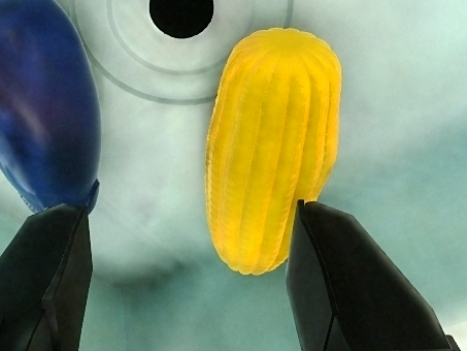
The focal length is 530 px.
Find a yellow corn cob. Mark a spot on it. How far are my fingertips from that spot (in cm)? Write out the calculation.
Where the fingertips would meet: pixel (189, 244), depth ~ 13.2 cm
Yellow corn cob: pixel (282, 85), depth ~ 12.2 cm
Forward = object depth - fingertip depth = 12.2 - 13.2 = -1.0 cm
Right of the fingertips ~ 2.1 cm
Down from the fingertips ~ -3.8 cm
Distance = sqrt(forward**2 + right**2 + down**2) = sqrt((-1.0)**2 + 2.1**2 + (-3.8)**2) = 4.5 cm
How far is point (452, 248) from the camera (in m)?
0.16
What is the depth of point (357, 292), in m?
0.10
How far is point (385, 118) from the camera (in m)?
0.17
